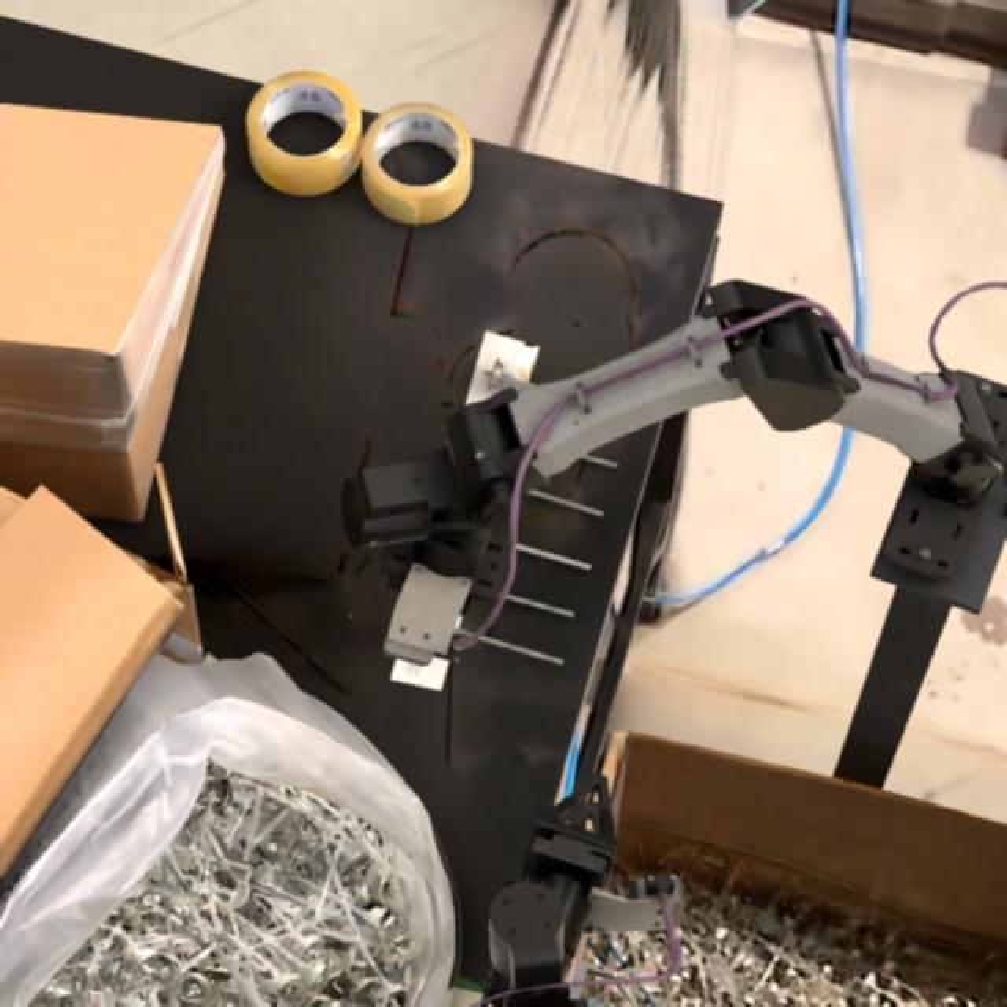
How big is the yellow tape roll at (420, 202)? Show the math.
Actual size ~ 11.4 cm
Opposite edges: (416, 102), (416, 225)
Size in the image = 225 - 102 = 123 px
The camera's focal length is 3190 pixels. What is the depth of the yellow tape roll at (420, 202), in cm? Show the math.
Depth = focal length * actual size / size in the image = 3190 * 11.4 / 123 = 295.7 cm
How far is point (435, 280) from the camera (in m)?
2.956
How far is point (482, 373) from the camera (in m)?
2.915
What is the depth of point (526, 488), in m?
2.539
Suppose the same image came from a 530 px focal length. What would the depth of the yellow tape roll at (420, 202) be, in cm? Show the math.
Depth = focal length * actual size / size in the image = 530 * 11.4 / 123 = 49.1 cm
